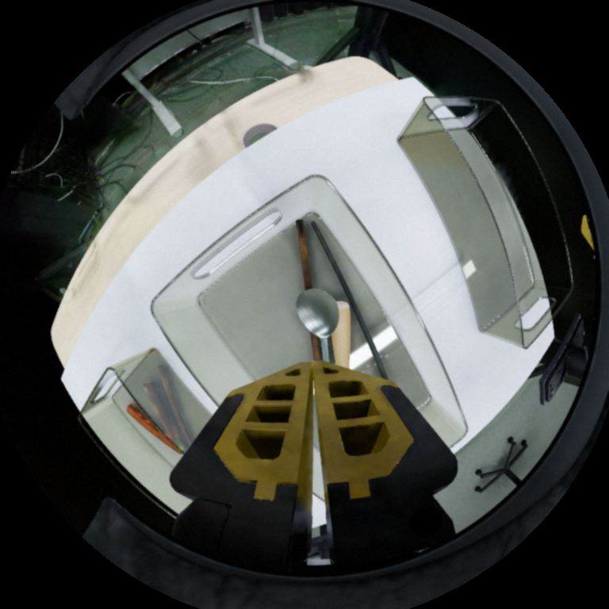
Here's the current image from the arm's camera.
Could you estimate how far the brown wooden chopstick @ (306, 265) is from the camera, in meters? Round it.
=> It's about 0.20 m away.
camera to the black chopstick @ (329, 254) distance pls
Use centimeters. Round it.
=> The camera is 20 cm from the black chopstick @ (329, 254).
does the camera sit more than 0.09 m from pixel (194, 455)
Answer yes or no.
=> No
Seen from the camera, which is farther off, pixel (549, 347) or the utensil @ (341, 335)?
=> Pixel (549, 347) is further.
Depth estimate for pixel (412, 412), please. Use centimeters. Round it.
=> Maybe 5 cm.
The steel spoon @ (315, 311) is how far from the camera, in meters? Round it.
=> Its depth is about 0.19 m.
